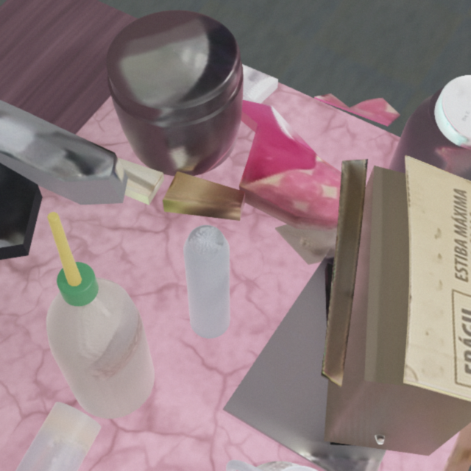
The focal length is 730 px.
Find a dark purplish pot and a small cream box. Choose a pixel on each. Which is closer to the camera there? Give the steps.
Dark purplish pot: pixel (151, 63), depth ≈ 93.3 cm
Small cream box: pixel (137, 182), depth ≈ 107.0 cm
Depths: 93.3 < 107.0
Closer: dark purplish pot
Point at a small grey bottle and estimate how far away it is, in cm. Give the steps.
Location: (213, 256)
Opposite edges: (186, 282), (229, 281)
Size in the image = √((229 − 186)² + (282 − 281)²) = 43 px
Physical size ≈ 5.1 cm
Depth = focal length × physical size ÷ size in the image = 730 × 5.1 ÷ 43 = 86.6 cm
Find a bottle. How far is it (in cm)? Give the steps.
Location: (115, 366)
Opposite edges: (58, 366), (145, 333)
Size in the image = √((145 − 58)² + (366 − 333)²) = 93 px
Physical size ≈ 9.8 cm
Depth = focal length × physical size ÷ size in the image = 730 × 9.8 ÷ 93 = 76.9 cm
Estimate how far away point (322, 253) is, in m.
1.028
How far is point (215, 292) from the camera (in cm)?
85.9
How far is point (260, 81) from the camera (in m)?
1.173
